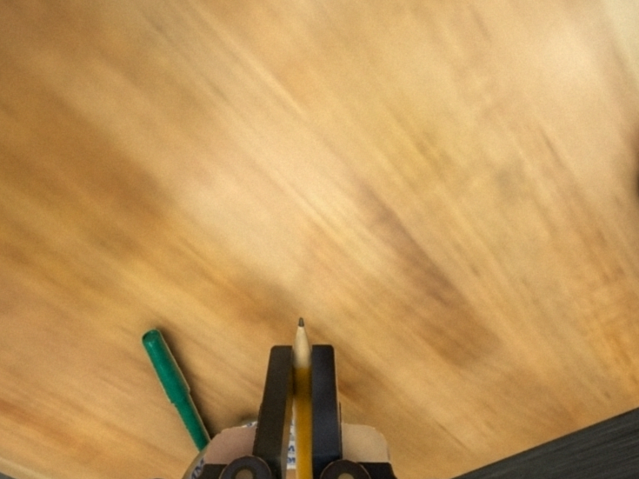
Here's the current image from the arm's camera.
Question: How far is the green writing utensil at pixel (195, 431) from where the picture was taken (inches)? Digits only.
Answer: 7.7

Question: How far does the green writing utensil at pixel (195, 431) sit from the point at (103, 156) (inches)? Digits only.
Answer: 5.5

Question: Order the point at (429, 126) and the point at (154, 327) by distance to the camera: which is closest?
Answer: point at (429, 126)

Question: Depth to the point at (361, 437), please. Measure in inches. Digits only.
Answer: 4.0

Question: From this vantage point, how far off is the point at (208, 169) (inches)? Digits only.
Answer: 5.2

Question: Estimate the distance between the camera and the point at (103, 156). Measure in inches. Digits only.
Answer: 5.1

